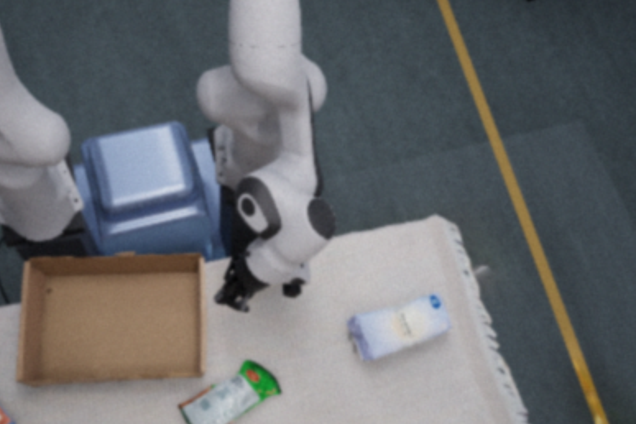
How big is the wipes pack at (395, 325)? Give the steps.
Physical size ≈ 21.5 cm
Edges: (355, 340), (445, 308)
Size in pixels = √((445 - 355)² + (340 - 308)²) = 96 px
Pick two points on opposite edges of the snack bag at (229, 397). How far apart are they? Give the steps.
Physical size ≈ 8.3 cm
Edges: (220, 382), (240, 415)
Size in pixels = √((240 - 220)² + (415 - 382)²) = 39 px
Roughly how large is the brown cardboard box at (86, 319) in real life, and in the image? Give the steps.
Physical size ≈ 37.3 cm
Edges: (19, 323), (206, 312)
Size in pixels = √((206 - 19)² + (323 - 312)²) = 187 px
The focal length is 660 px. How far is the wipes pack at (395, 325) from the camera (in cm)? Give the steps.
Depth = focal length × physical size / size in pixels = 660 × 21.5 / 96 = 147.8 cm
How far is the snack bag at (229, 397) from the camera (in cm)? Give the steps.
Depth = focal length × physical size / size in pixels = 660 × 8.3 / 39 = 140.5 cm
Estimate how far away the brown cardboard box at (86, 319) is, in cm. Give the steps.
Depth = focal length × physical size / size in pixels = 660 × 37.3 / 187 = 131.6 cm
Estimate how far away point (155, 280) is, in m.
1.504
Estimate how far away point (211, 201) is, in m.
2.076
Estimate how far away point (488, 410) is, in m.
1.512
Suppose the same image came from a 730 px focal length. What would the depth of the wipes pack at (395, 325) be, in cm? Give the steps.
Depth = focal length × physical size / size in pixels = 730 × 21.5 / 96 = 163.5 cm
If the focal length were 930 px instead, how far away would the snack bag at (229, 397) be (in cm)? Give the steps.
Depth = focal length × physical size / size in pixels = 930 × 8.3 / 39 = 197.9 cm
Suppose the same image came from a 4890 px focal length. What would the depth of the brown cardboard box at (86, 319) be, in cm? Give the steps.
Depth = focal length × physical size / size in pixels = 4890 × 37.3 / 187 = 975.4 cm
